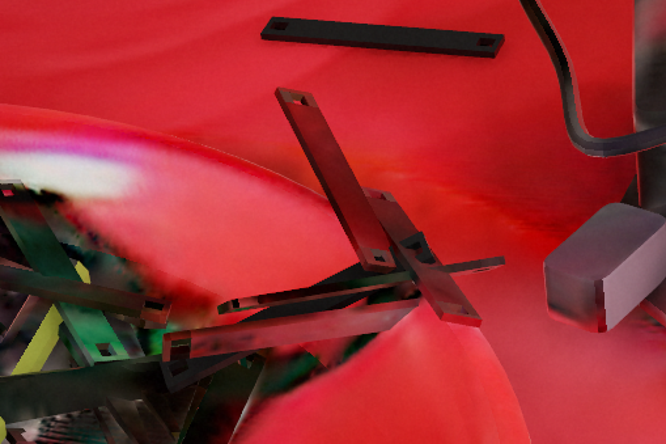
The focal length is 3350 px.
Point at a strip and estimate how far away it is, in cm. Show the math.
Pixel: (466, 39)
Edge pixels: (264, 27), (502, 46)
Apparent size = √((502 - 264)² + (46 - 27)²) = 239 px
Physical size ≈ 5.4 cm
Distance from the camera = focal length · physical size / apparent size = 3350 · 5.4 / 239 = 75.7 cm
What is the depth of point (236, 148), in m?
0.69
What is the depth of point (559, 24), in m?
0.72
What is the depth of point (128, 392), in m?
0.61
